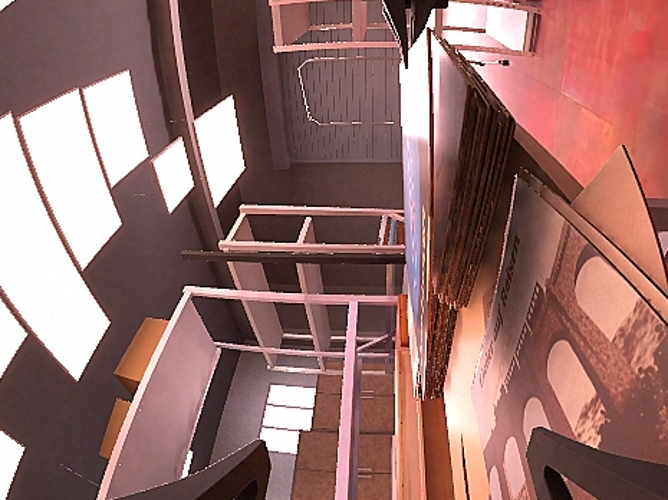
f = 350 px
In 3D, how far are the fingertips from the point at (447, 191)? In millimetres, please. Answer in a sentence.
Distance from the claw tips to the point at (447, 191) is estimated at 343 mm.
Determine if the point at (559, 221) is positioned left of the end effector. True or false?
false
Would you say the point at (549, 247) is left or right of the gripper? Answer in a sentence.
Measured against the claw, the point at (549, 247) lies right.
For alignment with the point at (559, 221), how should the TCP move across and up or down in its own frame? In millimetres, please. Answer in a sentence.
The alignment correction needed for the point at (559, 221) in the gripper's frame is 119 mm to the right and 62 mm up.
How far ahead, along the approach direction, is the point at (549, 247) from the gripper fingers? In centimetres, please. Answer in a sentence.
The remaining forward travel before the fingers are even with the point at (549, 247) is 14.6 cm.
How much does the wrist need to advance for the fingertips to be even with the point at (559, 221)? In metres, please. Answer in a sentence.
The approach depth from the fingertips to the point at (559, 221) is about 0.133 m.
